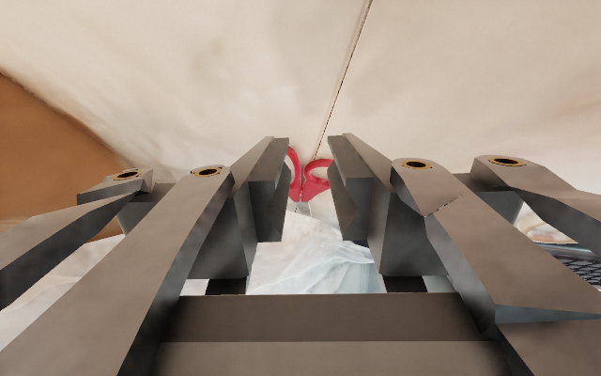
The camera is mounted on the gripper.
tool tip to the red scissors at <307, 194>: 12 centimeters
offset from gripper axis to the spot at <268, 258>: left: 4 centimeters / down: 12 centimeters
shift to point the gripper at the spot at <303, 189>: left: 0 centimeters / down: 6 centimeters
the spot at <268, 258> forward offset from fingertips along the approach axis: 6 centimeters
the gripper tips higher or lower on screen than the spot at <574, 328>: higher
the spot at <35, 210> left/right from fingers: left: 21 centimeters
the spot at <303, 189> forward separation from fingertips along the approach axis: 9 centimeters
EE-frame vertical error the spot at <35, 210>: down: 5 centimeters
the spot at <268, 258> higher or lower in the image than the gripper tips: lower
